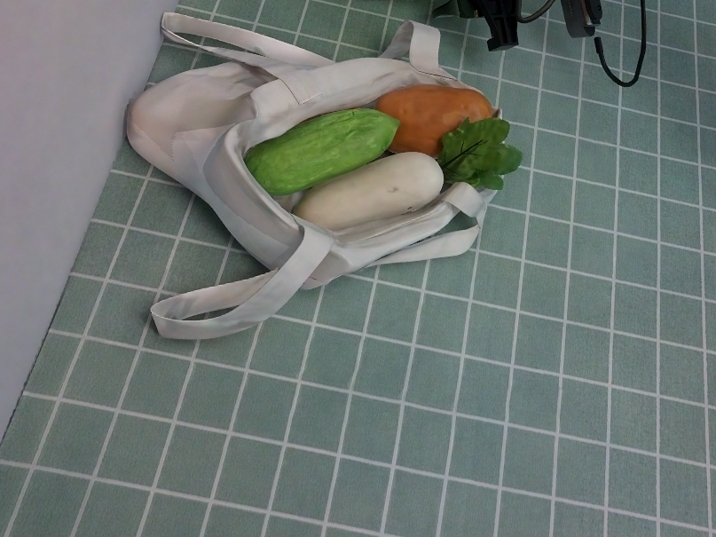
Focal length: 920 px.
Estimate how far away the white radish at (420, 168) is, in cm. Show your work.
Physical size ≈ 17.5 cm
Endpoints: (300, 199), (512, 146)
Size in pixels = √((512 − 300)² + (199 − 146)²) = 219 px
Distance from the camera = focal length × physical size / size in pixels = 920 × 17.5 / 219 = 73.5 cm
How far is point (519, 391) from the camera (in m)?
0.70
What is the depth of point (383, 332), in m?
0.71
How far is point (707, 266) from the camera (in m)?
0.80
